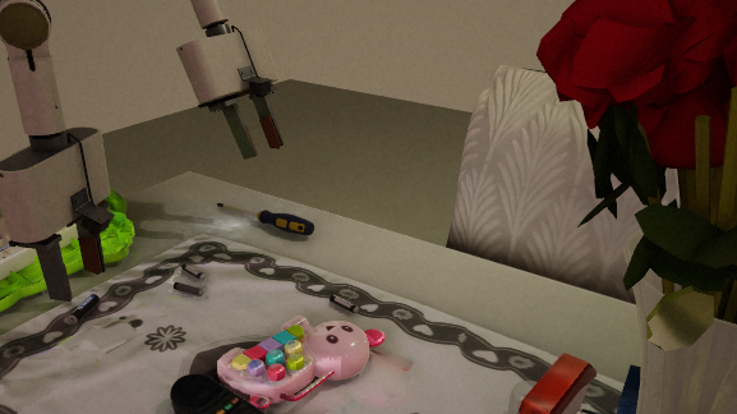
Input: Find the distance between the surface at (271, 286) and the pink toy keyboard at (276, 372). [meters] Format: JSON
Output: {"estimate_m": 0.23}
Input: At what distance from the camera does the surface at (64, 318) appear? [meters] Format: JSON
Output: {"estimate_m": 0.83}
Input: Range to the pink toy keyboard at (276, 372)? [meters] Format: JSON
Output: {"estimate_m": 0.67}
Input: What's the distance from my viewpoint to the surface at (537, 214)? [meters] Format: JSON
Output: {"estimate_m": 1.13}
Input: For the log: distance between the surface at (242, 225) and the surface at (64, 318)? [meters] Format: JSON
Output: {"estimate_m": 0.32}
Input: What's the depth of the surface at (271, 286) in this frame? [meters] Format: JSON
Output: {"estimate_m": 0.90}
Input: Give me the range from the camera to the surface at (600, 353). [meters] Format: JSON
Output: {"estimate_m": 0.77}
